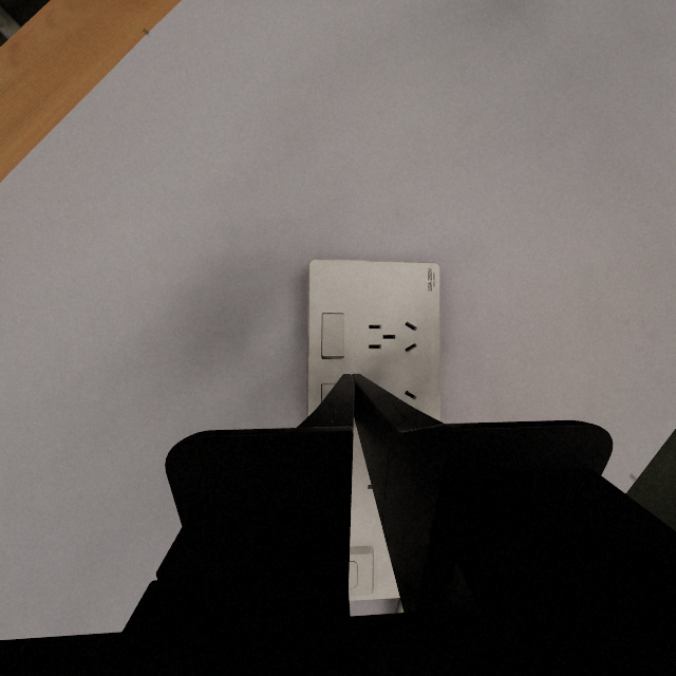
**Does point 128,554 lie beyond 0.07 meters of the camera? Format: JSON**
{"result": true}

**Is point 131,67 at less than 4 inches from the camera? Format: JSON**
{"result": false}

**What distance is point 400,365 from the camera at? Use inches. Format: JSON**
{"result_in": 5.5}

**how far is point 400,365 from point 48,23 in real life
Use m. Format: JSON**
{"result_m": 0.382}

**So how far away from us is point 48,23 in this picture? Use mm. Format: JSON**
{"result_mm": 171}

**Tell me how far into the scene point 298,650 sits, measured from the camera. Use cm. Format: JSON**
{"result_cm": 2.6}

